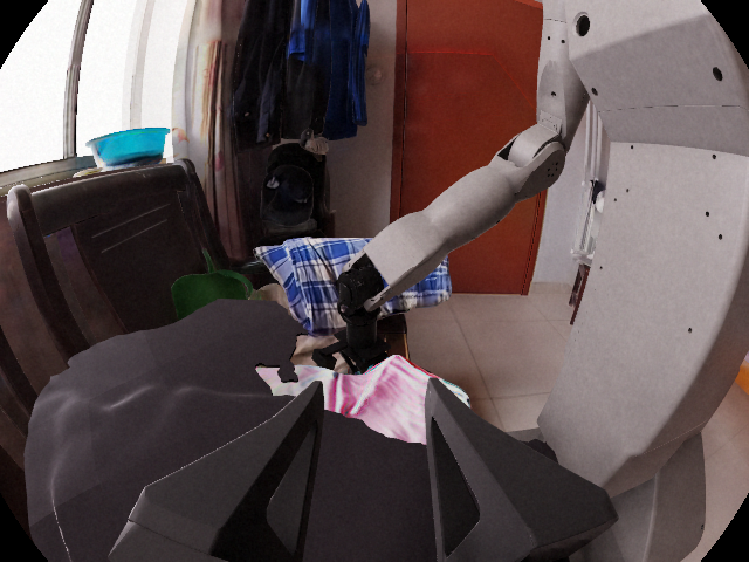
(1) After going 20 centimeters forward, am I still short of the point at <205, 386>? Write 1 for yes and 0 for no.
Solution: 0
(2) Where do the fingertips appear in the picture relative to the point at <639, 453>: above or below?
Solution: Above.
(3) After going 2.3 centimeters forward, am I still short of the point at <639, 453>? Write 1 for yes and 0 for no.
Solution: 0
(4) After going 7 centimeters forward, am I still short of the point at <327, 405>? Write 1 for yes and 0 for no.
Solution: 1
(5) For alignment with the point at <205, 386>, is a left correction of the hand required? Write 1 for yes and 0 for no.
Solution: 1
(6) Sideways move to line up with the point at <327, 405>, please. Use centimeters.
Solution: Left: 4.5 centimeters.
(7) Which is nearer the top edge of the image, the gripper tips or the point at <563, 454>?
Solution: The gripper tips.
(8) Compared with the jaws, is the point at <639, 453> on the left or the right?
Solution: Right.
